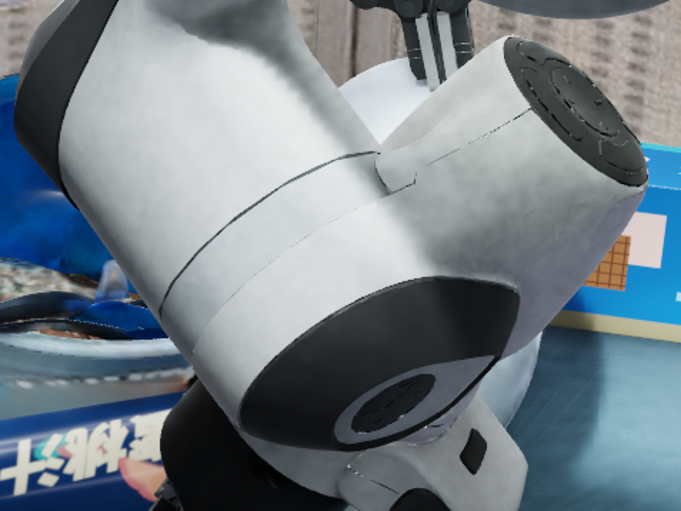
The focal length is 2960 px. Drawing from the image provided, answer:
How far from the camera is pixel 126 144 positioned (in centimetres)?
97.2

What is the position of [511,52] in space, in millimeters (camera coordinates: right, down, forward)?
(59, -70, 1013)

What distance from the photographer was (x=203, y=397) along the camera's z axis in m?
1.108

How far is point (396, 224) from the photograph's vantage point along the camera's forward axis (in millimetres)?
959

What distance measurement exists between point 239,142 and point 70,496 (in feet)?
1.504

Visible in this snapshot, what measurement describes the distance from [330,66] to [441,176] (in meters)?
0.948

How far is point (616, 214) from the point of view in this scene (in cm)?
101.3

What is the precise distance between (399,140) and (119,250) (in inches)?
4.40

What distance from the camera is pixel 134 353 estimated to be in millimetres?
1411

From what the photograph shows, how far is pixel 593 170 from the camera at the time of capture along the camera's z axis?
0.995 meters

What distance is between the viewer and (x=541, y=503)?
1480 mm

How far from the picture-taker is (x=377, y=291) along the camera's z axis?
3.106 feet

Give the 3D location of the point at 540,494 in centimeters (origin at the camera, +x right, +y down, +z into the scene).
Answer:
(10.0, 12.0, 148.7)

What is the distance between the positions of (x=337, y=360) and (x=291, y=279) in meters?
0.030

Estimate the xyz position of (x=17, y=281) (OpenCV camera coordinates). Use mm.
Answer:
(-168, 14, 1537)

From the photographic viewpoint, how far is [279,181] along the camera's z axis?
3.139ft
